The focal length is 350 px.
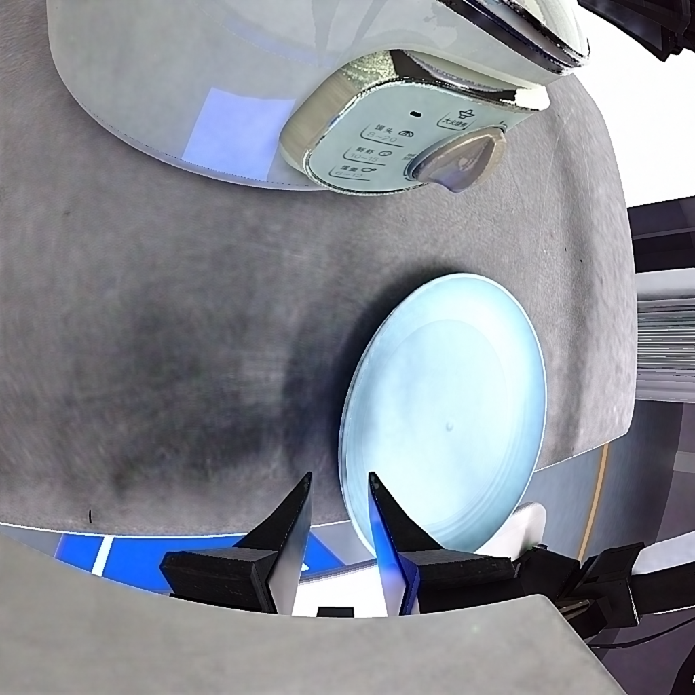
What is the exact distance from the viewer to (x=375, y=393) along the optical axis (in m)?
0.194

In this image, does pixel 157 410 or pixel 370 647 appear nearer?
pixel 370 647

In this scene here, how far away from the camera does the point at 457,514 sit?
0.233 m

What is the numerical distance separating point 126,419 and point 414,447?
162 millimetres

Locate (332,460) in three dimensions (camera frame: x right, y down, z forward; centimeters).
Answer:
(-0.8, 6.2, 18.4)

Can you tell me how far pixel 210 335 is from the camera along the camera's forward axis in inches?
5.96

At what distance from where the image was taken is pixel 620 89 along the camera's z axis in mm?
480

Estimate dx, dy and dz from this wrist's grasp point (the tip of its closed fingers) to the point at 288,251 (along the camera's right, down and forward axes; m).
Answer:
(-0.027, -0.110, 0.017)

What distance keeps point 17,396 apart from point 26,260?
5.9cm

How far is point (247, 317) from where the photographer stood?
0.526ft

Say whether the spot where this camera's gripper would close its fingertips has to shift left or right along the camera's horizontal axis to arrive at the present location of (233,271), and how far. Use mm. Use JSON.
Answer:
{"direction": "left", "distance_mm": 50}

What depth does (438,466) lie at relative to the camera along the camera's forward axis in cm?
22.1

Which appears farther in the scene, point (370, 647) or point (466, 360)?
point (466, 360)

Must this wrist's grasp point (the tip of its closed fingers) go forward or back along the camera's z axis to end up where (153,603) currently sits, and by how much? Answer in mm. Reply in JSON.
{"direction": "back", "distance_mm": 132}

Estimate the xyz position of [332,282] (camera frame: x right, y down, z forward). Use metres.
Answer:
(-0.008, -0.034, 0.184)

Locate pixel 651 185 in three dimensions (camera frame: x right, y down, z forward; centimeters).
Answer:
(103.4, -55.1, 78.3)

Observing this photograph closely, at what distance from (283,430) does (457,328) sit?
13.3 centimetres

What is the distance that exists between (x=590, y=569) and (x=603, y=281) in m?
0.392

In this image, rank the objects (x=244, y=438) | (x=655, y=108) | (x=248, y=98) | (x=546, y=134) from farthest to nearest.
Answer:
(x=655, y=108) > (x=546, y=134) > (x=244, y=438) > (x=248, y=98)

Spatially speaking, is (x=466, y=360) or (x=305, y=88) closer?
(x=305, y=88)

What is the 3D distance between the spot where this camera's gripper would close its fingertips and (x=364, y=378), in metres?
0.056

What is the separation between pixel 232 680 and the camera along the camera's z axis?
0.049ft

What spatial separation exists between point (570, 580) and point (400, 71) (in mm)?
410

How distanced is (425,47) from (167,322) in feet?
0.460

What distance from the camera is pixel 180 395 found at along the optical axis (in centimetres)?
14.4

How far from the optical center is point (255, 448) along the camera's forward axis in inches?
6.37

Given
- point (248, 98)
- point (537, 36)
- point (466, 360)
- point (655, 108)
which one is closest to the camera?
point (537, 36)
